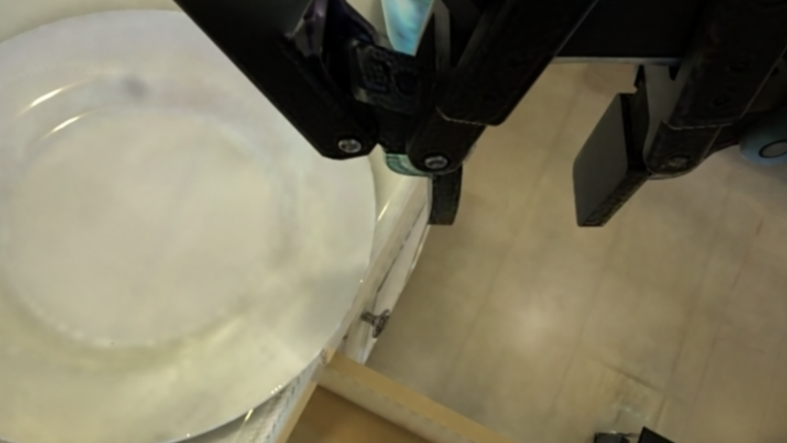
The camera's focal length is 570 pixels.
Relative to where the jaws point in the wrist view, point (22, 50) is 10.8 centimeters up.
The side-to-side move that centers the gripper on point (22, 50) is 21.3 centimeters left.
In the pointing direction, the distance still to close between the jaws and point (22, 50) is 7.3 centimeters.
